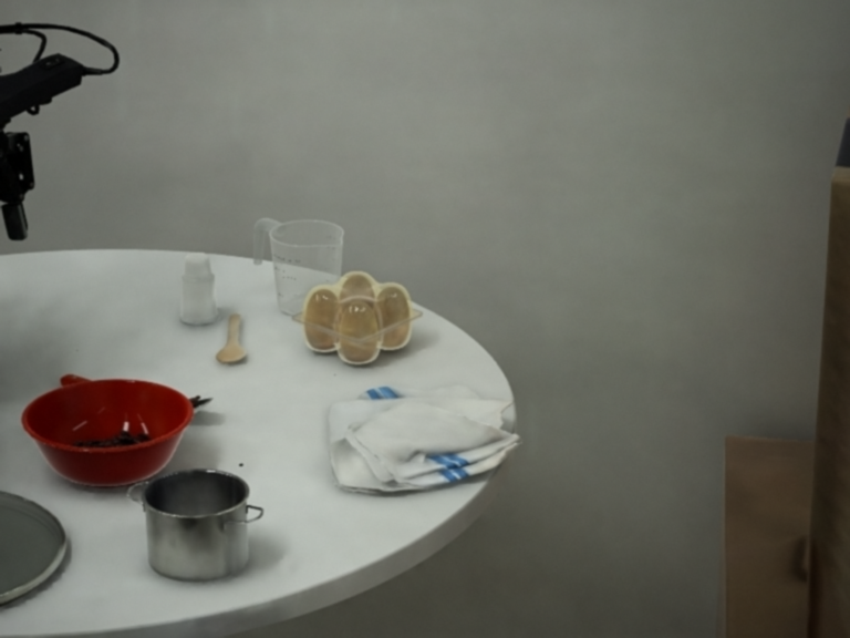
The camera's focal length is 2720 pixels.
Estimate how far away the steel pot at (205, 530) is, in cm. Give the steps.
Real size ~ 10.0 cm
Edges: (147, 541), (254, 506)
Size in pixels = sqrt((254 - 147)**2 + (541 - 506)**2) = 113 px
Distance from the camera = focal length * real size / size in pixels = 2720 * 10.0 / 113 = 240.7 cm
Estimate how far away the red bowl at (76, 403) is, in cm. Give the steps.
Real size ~ 14.6 cm
Edges: (26, 433), (183, 433)
Size in pixels = 183 - 26 = 157 px
Distance from the camera = focal length * real size / size in pixels = 2720 * 14.6 / 157 = 252.9 cm
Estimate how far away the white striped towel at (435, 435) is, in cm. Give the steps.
Real size ~ 17.3 cm
Edges: (328, 443), (505, 430)
Size in pixels = sqrt((505 - 328)**2 + (443 - 430)**2) = 177 px
Distance from the camera = focal length * real size / size in pixels = 2720 * 17.3 / 177 = 265.9 cm
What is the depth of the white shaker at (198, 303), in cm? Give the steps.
Real size ~ 5.7 cm
Edges: (197, 274), (200, 326)
Size in pixels = sqrt((200 - 197)**2 + (326 - 274)**2) = 52 px
Distance from the camera = focal length * real size / size in pixels = 2720 * 5.7 / 52 = 298.2 cm
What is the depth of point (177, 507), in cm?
244.3
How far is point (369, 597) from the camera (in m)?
3.429
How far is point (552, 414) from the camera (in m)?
3.260
